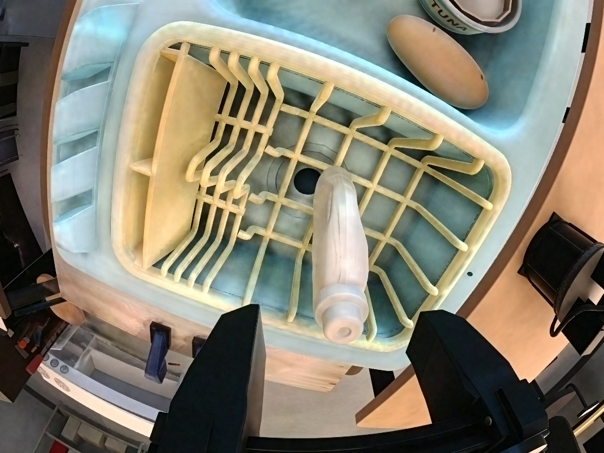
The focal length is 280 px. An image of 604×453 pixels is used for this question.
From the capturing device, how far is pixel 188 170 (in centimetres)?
12.0

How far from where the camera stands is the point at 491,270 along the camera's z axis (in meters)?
0.276

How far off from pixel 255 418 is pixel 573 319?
319 mm

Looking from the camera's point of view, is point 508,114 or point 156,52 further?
point 508,114

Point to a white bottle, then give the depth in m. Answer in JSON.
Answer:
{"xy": [334, 263], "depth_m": 0.098}

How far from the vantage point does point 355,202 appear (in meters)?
0.109

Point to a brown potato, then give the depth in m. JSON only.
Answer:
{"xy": [413, 46], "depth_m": 0.112}

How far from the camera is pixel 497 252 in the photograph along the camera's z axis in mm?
132

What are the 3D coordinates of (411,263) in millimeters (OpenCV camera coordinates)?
(66, 23, 157)

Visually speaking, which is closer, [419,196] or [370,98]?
[370,98]

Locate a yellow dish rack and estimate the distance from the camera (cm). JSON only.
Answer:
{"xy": [169, 117], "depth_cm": 10.1}

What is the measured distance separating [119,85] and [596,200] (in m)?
0.494

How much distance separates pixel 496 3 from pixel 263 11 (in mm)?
141

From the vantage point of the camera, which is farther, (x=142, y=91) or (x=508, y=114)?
(x=508, y=114)

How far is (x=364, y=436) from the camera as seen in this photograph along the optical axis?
4.7cm

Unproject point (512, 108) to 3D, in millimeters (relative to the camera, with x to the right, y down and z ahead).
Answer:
(116, -65, 111)

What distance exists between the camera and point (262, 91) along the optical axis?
122 mm

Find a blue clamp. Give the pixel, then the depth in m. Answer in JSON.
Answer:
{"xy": [162, 347], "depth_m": 0.254}

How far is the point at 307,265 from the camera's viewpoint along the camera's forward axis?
0.193m

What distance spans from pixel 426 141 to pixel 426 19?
0.313 feet

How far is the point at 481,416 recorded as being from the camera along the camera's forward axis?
0.148 ft
